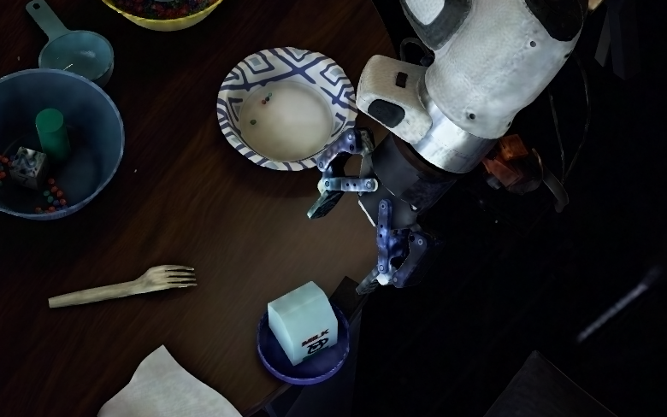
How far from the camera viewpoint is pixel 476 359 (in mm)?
2784

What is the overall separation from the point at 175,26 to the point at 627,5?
0.704 metres

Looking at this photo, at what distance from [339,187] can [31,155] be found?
0.365 meters

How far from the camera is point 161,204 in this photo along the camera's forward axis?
1.751m

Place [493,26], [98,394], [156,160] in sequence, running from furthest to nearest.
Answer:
[156,160] → [98,394] → [493,26]

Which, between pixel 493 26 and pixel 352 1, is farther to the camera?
pixel 352 1

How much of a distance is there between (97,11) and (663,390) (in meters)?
1.318

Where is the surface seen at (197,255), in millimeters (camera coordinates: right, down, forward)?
(-140, 49, 1725)

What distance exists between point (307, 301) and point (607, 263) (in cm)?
134.3

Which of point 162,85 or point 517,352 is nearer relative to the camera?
point 162,85

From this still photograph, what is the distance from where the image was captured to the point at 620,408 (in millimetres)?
2751

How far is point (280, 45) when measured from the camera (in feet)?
6.050

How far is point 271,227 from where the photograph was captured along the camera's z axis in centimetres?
174.3

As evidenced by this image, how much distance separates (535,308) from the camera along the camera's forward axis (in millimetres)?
2829

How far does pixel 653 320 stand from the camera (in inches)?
111.22

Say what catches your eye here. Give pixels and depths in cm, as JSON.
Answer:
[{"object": "dark blue bowl", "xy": [17, 102], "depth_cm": 176.2}, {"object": "jar lid", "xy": [298, 373], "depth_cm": 166.7}, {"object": "white patterned dish", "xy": [282, 132], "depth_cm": 179.3}]

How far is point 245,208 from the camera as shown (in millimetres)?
1752

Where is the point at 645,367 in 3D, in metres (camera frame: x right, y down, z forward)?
(0.514, 0.262, 2.786)
